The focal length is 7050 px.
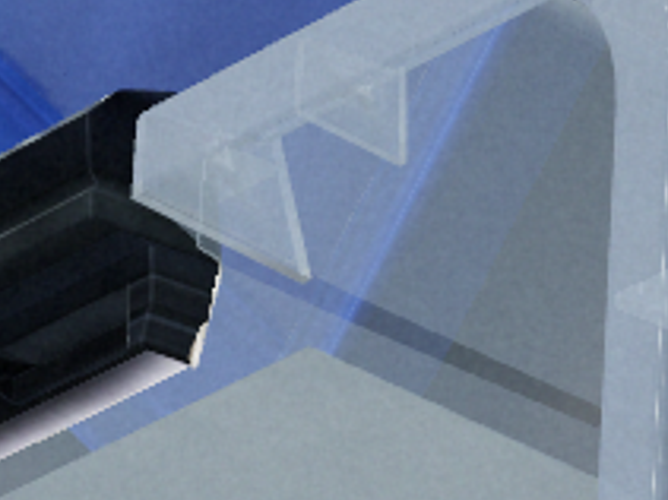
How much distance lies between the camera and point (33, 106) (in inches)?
47.99

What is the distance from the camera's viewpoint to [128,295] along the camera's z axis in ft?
2.813

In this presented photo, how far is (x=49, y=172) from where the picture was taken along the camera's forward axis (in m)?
0.860

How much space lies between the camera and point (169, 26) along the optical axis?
46.90 inches

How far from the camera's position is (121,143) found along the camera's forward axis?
85.8cm
